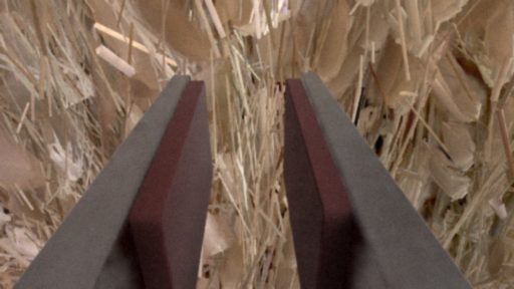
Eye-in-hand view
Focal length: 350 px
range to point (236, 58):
12.2 cm
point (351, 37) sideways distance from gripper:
right: 4.4 cm
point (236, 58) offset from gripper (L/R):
left: 0.4 cm
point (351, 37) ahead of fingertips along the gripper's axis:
8.1 cm
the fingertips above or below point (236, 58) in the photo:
below
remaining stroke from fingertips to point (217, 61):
5.8 cm
